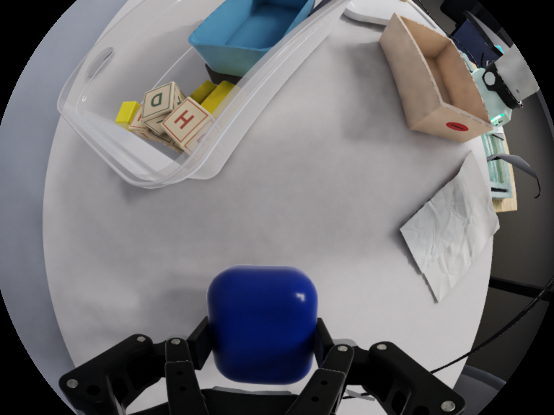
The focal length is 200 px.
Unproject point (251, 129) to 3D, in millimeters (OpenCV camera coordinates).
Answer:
(-25, -78, 186)

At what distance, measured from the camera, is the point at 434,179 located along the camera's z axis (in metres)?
0.185

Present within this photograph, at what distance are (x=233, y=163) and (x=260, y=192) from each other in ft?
0.124

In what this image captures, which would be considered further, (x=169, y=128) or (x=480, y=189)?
(x=480, y=189)

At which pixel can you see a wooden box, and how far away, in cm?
(451, 98), 18.7 cm

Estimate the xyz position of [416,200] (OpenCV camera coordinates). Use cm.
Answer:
(15.4, -0.8, 18.3)

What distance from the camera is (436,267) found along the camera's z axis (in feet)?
0.574

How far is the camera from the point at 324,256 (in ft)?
0.584

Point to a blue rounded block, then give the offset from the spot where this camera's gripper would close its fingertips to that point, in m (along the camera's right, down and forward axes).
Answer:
[271, 301], offset (0.007, -0.036, -0.028)

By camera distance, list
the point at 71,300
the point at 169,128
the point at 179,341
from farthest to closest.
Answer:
the point at 71,300, the point at 169,128, the point at 179,341

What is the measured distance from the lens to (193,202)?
180 millimetres

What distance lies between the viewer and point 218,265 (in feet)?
0.579

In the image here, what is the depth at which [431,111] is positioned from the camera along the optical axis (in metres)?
0.142

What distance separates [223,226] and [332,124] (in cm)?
14.9

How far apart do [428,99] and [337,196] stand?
14.7 cm

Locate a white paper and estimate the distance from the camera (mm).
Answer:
(445, 233), 176 mm

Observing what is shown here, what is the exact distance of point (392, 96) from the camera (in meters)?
0.192

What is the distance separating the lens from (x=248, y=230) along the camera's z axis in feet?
0.587

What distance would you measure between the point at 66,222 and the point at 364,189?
40.2 cm
